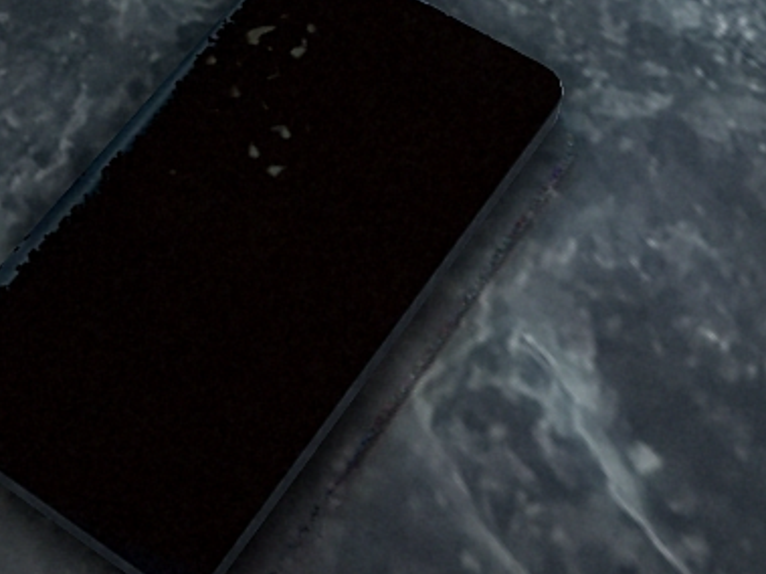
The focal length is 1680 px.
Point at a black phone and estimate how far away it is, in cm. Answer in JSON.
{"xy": [298, 130], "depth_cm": 42.0}
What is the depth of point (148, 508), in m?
0.369
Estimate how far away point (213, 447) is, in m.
0.376
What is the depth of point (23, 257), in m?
0.403
